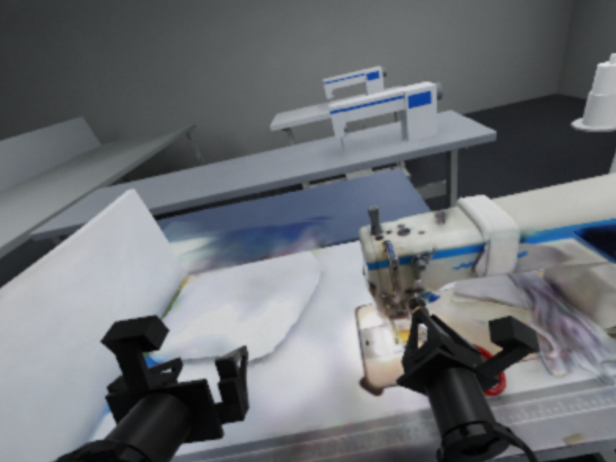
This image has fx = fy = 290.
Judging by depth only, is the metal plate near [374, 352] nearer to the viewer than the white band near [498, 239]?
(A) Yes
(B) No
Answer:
B
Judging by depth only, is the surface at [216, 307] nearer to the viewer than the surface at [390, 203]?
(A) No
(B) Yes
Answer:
B
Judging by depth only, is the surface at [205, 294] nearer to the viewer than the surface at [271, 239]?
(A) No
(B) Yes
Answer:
B
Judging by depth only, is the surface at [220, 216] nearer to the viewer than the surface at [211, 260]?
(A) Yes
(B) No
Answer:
B
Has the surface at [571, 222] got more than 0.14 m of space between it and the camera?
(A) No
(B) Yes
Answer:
B
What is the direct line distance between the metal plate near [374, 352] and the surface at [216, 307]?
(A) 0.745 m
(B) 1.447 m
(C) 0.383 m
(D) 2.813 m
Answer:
C
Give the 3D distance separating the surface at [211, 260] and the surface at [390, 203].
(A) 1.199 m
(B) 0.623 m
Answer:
B
